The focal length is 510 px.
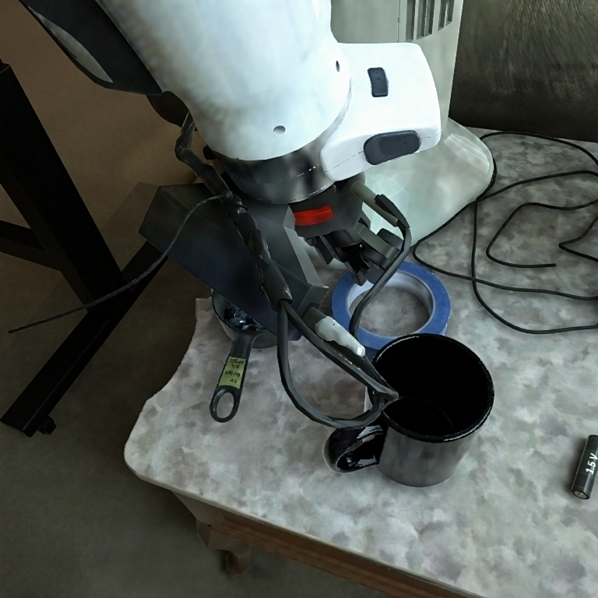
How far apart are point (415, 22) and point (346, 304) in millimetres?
240

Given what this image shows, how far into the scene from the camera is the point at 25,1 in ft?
0.763

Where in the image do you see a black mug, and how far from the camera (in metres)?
(431,368), 0.388 metres

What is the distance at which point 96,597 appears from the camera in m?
0.852

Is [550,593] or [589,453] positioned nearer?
[550,593]

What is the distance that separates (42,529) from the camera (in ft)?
3.036

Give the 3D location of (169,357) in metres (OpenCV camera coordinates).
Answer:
(-0.289, 0.129, 1.132)

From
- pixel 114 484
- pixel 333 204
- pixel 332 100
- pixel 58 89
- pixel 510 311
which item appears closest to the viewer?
pixel 332 100

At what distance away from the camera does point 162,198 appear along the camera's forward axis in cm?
32.5

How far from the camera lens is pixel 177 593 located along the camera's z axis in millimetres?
846

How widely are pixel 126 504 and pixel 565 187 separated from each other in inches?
34.77

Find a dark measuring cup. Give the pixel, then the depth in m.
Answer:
(232, 374), 0.418 m

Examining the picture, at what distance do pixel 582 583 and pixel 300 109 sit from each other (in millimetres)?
354

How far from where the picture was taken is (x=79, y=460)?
100.1 centimetres

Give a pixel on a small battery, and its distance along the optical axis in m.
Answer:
[585, 469], 0.374 m

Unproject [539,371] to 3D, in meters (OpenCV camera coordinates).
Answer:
(0.208, 0.062, 0.439)

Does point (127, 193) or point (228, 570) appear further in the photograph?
point (127, 193)

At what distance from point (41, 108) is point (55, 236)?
47.36 inches

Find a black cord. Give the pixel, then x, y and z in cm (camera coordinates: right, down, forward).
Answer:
(487,308), at (17.8, 0.9, 47.8)

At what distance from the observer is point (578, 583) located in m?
0.342

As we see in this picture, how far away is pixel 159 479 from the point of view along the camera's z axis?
0.406 meters
